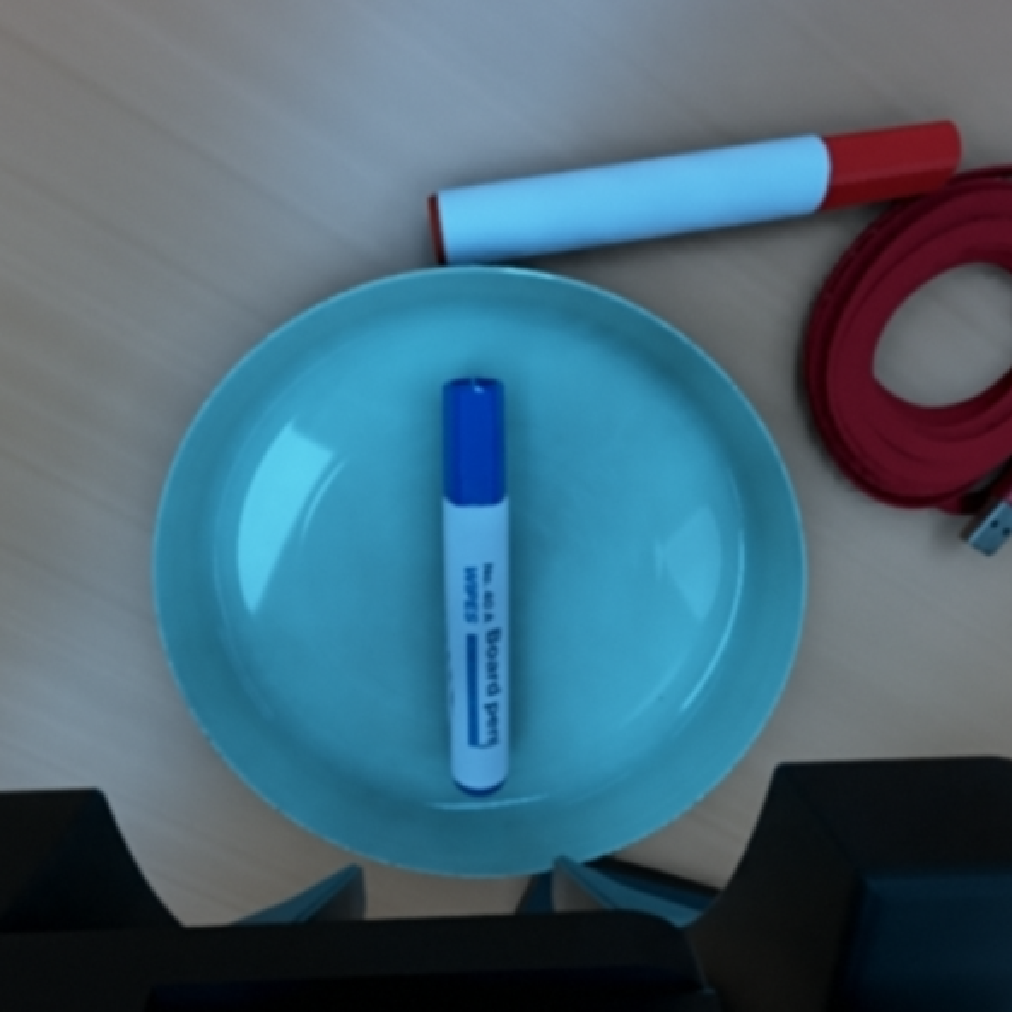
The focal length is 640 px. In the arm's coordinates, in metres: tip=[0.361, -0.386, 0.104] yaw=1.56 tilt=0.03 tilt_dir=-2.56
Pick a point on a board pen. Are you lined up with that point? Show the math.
Board pen: at (470, 643)
Where the gripper would land: (459, 722)
Error right in the image ≈ 0.004 m
Error up in the image ≈ 0.028 m
Image right, in the arm's axes = (cos(yaw), sin(yaw)) = (cos(1.56), sin(1.56)) = (0.011, 1.000)
Image up, in the arm's axes = (-sin(yaw), cos(yaw)) = (-1.000, 0.011)
Move = error right * image right + error up * image up = 0.004 * (0.011, 1.000) + 0.028 * (-1.000, 0.011) = (-0.028, 0.004) m
Target = tip + move = (0.361, -0.386) + (-0.028, 0.004) = (0.333, -0.382) m
Distance to move = sqrt((-0.028)^2 + 0.004^2) = 0.028 m
Lined up (within 0.02 m)? 0.028 >= 0.02, so no
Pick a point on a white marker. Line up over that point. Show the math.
White marker: at (761, 175)
Where the gripper would land: (459, 722)
Error right in the image ≈ 0.073 m
Error up in the image ≈ 0.148 m
Image right, in the arm's axes = (cos(yaw), sin(yaw)) = (cos(1.56), sin(1.56)) = (0.011, 1.000)
Image up, in the arm's axes = (-sin(yaw), cos(yaw)) = (-1.000, 0.011)
Move = error right * image right + error up * image up = 0.073 * (0.011, 1.000) + 0.148 * (-1.000, 0.011) = (-0.147, 0.075) m
Target = tip + move = (0.361, -0.386) + (-0.147, 0.075) = (0.214, -0.311) m
Distance to move = sqrt((-0.147)^2 + 0.075^2) = 0.165 m
Lined up already (within 0.02 m)? 0.165 >= 0.02, so no
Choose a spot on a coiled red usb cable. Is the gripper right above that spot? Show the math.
Coiled red usb cable: at (906, 452)
Where the gripper would land: (459, 722)
Error right in the image ≈ 0.125 m
Error up in the image ≈ 0.077 m
Image right, in the arm's axes = (cos(yaw), sin(yaw)) = (cos(1.56), sin(1.56)) = (0.011, 1.000)
Image up, in the arm's axes = (-sin(yaw), cos(yaw)) = (-1.000, 0.011)
Move = error right * image right + error up * image up = 0.125 * (0.011, 1.000) + 0.077 * (-1.000, 0.011) = (-0.076, 0.126) m
Target = tip + move = (0.361, -0.386) + (-0.076, 0.126) = (0.285, -0.260) m
Distance to move = sqrt((-0.076)^2 + 0.126^2) = 0.147 m
Lined up (within 0.02 m)? 0.147 >= 0.02, so no
